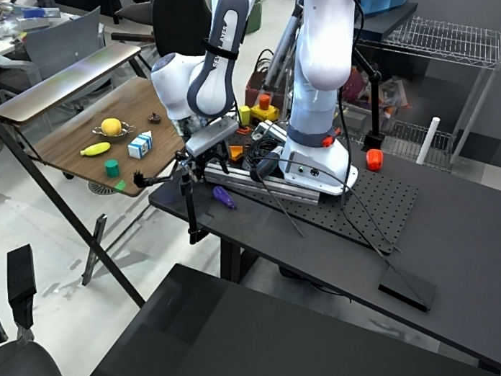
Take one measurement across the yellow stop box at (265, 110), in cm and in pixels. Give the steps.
Actual size ~ 10.2 cm
Edges: (249, 109), (279, 111)
Size in pixels = sqrt((279 - 249)**2 + (111 - 109)**2) = 30 px
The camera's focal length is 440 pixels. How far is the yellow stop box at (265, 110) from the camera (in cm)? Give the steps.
Depth = focal length * actual size / size in pixels = 440 * 10.2 / 30 = 149.6 cm
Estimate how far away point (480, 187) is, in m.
1.299
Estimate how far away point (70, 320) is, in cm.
175.3
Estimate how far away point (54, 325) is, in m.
1.735
